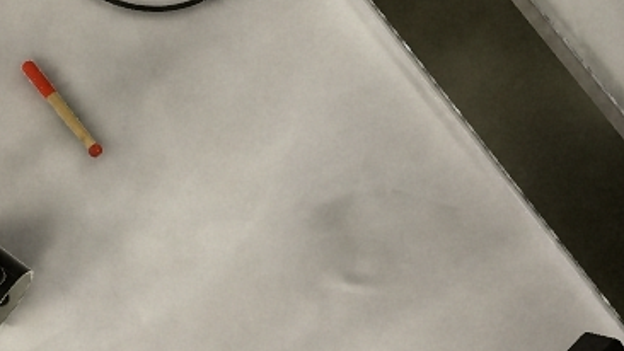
**How far into the scene is the point at [290, 172], counting from the camera? A rough figure will do.**
2.4 m

**How far into the scene is the point at [215, 317], counting from the camera? A rough figure will do.**
2.4 m

**How far into the scene is the point at [299, 155], counting from the camera? A rough figure will do.**
2.4 m

**How far into the scene is the point at [456, 24], counting from the camera? A rough figure will do.**
3.4 m

**How far into the scene is the point at [479, 348], counting from the camera? A rough figure will do.**
2.4 m

**How far into the scene is the point at [336, 65], counting from the camera? A rough figure will do.**
2.5 m

**How far away does the point at [468, 97] sit from the point where this was shot? A rough figure will do.**
3.3 m

**Estimate, in the real 3D scene, the distance from the point at [299, 155] to the point at [215, 317]. A rough figure will do.**
0.2 m

